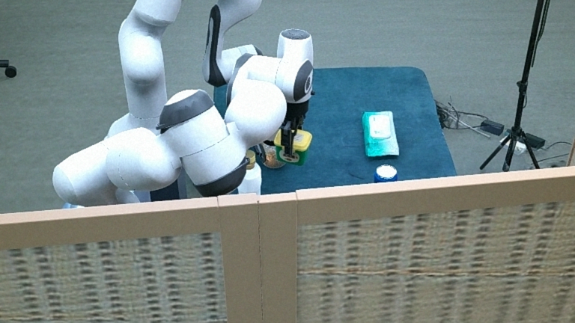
Input: Camera distance of pixel column 207, row 78 (centimeters)? Reply in plain English.
Output: The depth is 237 centimetres.
Input: Depth of pixel column 196, row 173 from the viewer (centimeters)? Reply in plain English.
Output: About 159 centimetres from the camera.
Input: Checking: how far is pixel column 179, row 128 from my camera right now (centimeters)? Reply in plain English.
Output: About 156 centimetres from the camera.
Input: What's the depth to pixel column 243, row 167 (centimeters)? Reply in plain English.
Output: It's about 161 centimetres away.
Input: Which is nearer to us in this shot, pixel column 335, row 233 or pixel column 65, row 198? Reply in plain English.
Output: It looks like pixel column 335, row 233 is nearer.
Input: What's the z-distance of pixel column 144, row 302 from the camera (centimeters)? Reply in plain English.
Output: The camera is 89 centimetres from pixel column 144, row 302.
Input: How far off is pixel column 179, row 128 from pixel column 207, row 78 (centimeters)? Reply in plain English.
Output: approx 83 centimetres
